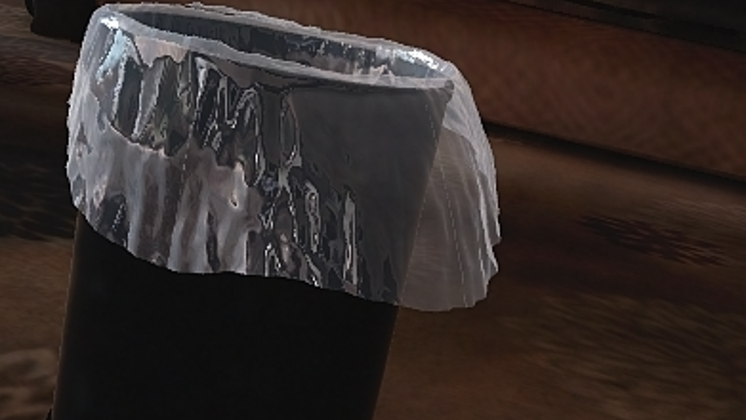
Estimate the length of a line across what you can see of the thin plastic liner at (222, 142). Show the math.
Real span ≈ 23.7 cm
Edge pixels: (68, 118), (496, 185)
Span in pixels = √((496 − 68)² + (185 − 118)²) = 433 px
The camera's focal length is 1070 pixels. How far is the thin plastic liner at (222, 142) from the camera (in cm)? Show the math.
Distance = focal length × real span / span in pixels = 1070 × 23.7 / 433 = 58.6 cm
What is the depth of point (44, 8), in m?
2.240
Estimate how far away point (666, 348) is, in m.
1.072
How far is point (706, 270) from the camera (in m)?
1.432
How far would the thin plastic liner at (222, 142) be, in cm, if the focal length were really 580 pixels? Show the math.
Distance = focal length × real span / span in pixels = 580 × 23.7 / 433 = 31.7 cm
